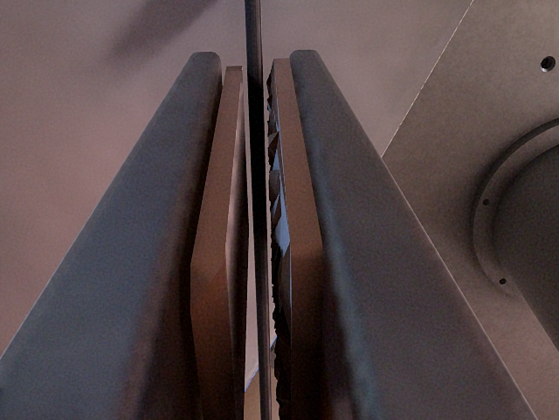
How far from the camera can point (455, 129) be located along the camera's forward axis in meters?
0.508

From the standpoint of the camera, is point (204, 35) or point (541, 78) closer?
point (204, 35)

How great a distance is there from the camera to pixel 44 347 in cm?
2.8

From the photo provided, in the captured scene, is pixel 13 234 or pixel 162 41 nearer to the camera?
pixel 162 41

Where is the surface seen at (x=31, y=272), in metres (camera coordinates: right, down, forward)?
(-0.062, 0.016, 0.151)

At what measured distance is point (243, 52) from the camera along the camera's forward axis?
12.7cm

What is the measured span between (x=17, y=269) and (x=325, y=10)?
0.317 ft

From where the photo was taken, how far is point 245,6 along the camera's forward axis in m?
0.072

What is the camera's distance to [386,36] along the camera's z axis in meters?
0.126

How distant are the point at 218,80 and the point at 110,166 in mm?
72

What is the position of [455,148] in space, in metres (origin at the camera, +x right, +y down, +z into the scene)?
(0.150, -0.053, 0.516)

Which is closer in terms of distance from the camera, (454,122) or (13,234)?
(13,234)

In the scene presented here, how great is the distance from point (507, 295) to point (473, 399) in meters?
0.610

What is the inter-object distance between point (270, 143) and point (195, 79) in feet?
0.048

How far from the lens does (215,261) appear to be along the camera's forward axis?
0.121 feet

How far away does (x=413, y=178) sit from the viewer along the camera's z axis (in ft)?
1.735

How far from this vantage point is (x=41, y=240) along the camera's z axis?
0.147 meters

